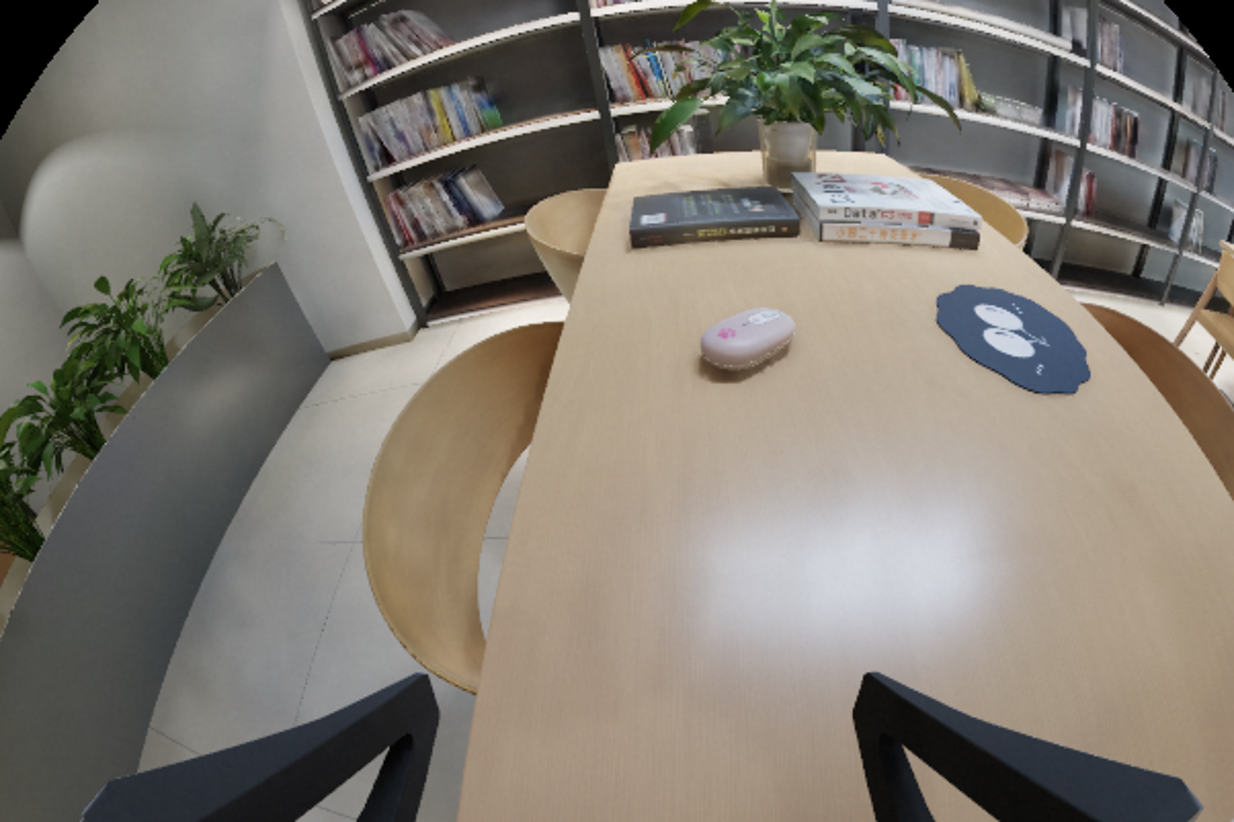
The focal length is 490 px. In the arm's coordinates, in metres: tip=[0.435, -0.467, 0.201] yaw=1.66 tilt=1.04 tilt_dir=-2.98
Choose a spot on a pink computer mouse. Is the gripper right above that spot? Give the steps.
Pink computer mouse: at (763, 324)
Going straight down, the gripper lands at: (686, 782)
Error right in the picture: about 0.095 m
Error up in the picture: about 0.362 m
Picture right, in the arm's axes = (cos(yaw), sin(yaw)) = (cos(1.66), sin(1.66)) = (-0.089, 0.996)
Picture up, in the arm's axes = (-sin(yaw), cos(yaw)) = (-0.996, -0.089)
Move = error right * picture right + error up * picture up = 0.095 * (-0.089, 0.996) + 0.362 * (-0.996, -0.089) = (-0.369, 0.062) m
Target = tip + move = (0.435, -0.467) + (-0.369, 0.062) = (0.066, -0.405) m
Length of the move = sqrt((-0.369)^2 + 0.062^2) = 0.374 m
Lined up (within 0.02 m)? 0.374 >= 0.02, so no
